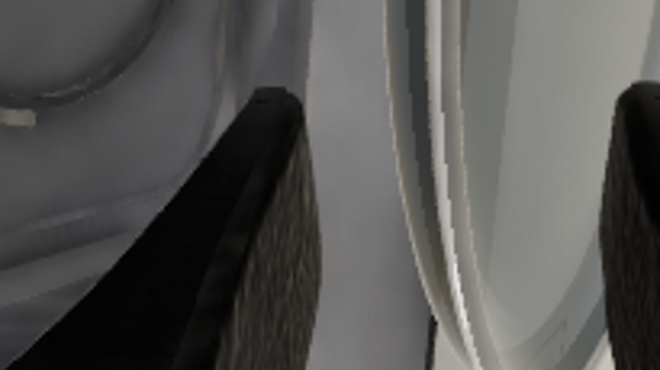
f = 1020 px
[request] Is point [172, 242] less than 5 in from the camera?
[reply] Yep
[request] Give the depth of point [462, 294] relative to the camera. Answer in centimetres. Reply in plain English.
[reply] Looking through the camera, point [462, 294] is about 14.2 cm away.
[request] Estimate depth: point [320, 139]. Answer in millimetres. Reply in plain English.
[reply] Point [320, 139] appears at a camera distance of 181 mm.
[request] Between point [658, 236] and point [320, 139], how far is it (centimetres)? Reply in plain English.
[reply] A string stretched from point [320, 139] to point [658, 236] would measure 10.5 cm.
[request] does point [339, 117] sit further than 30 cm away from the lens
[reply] Nope
